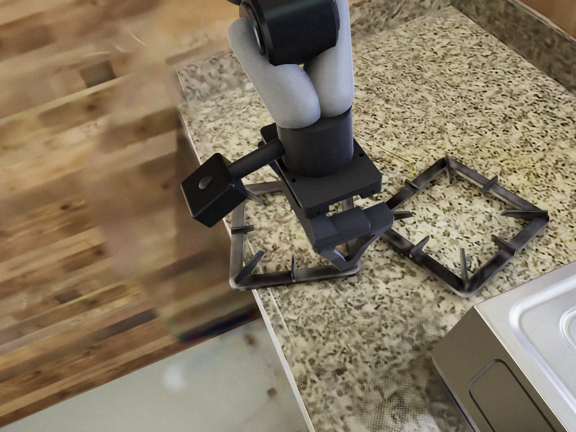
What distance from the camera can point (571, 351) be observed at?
1.456ft

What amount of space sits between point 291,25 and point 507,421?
0.378m

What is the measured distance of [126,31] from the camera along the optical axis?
849 mm

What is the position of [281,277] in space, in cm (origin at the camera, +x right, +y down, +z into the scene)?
(-0.9, 8.2, 67.8)

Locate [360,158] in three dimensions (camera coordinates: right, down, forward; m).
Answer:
(0.056, -0.045, 0.394)

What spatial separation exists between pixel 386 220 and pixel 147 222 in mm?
857

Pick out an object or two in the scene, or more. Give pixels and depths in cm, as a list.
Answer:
- black burner grate [477, 281]: 62.7 cm

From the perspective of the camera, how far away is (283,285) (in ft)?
2.225

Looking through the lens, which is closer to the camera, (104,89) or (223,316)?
(104,89)

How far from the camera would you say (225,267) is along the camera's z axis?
1.365m

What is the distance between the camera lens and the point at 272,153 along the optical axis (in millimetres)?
379

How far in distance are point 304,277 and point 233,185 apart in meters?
0.326

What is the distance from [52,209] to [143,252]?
0.803 feet

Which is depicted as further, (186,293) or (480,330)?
(186,293)

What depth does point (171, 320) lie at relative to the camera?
1.438m

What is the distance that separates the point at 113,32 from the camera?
841 millimetres

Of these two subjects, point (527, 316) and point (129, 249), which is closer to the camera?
point (527, 316)

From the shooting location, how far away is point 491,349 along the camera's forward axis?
46.3 centimetres
